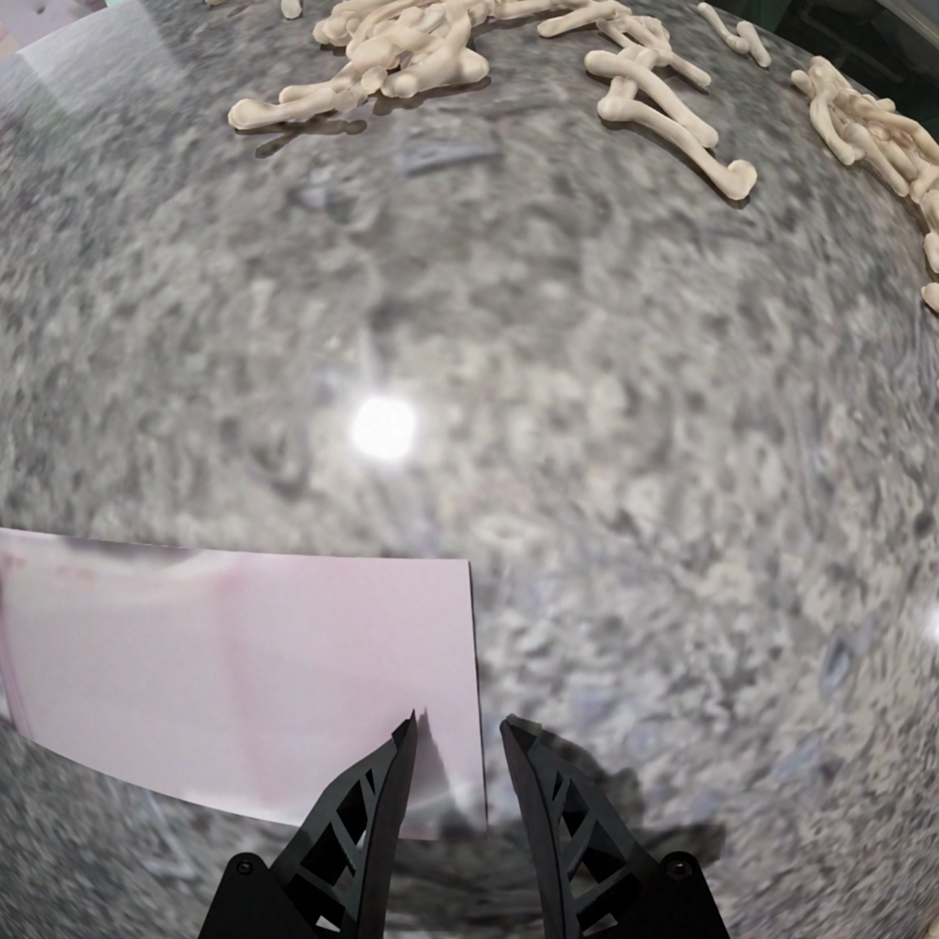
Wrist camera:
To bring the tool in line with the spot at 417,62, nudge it left.
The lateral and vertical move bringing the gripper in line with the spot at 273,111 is 8.7 centimetres left and 22.3 centimetres up.
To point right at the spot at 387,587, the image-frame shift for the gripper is up.
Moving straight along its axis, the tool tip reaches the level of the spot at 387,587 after 2.1 centimetres.
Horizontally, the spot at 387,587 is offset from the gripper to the left.
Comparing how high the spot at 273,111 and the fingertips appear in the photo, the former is higher.
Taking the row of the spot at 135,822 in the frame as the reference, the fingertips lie above it.
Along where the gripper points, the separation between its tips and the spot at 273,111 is 7.5 centimetres.
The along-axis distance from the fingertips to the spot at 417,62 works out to 9.2 centimetres.
